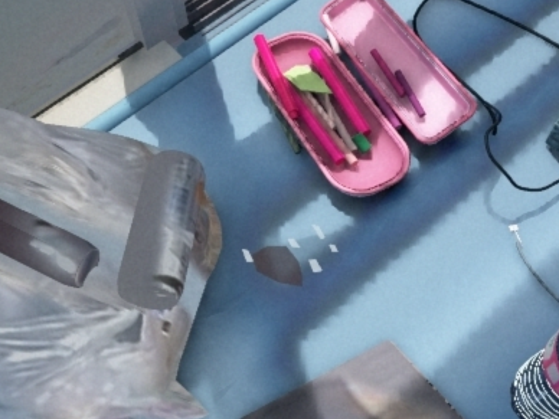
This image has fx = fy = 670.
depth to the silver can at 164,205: 60 cm
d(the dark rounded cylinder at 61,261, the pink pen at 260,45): 36 cm
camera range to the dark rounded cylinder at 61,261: 56 cm
